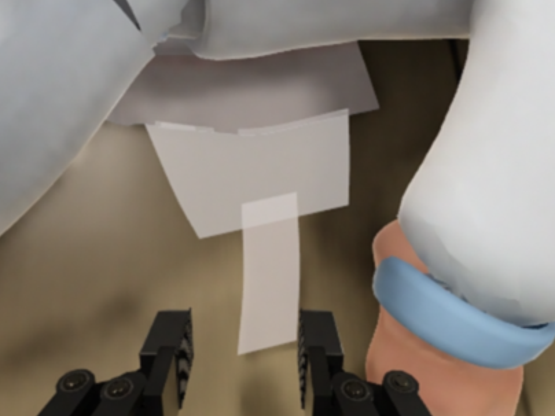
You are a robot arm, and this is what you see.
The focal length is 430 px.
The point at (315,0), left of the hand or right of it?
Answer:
right
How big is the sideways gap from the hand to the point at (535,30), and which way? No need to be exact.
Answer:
right by 3 inches
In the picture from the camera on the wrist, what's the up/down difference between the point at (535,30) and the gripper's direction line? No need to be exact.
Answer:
up by 3 inches
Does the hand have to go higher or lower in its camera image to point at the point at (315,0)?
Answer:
up
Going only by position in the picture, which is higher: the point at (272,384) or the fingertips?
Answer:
the fingertips
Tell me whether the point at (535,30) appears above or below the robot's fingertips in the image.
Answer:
above
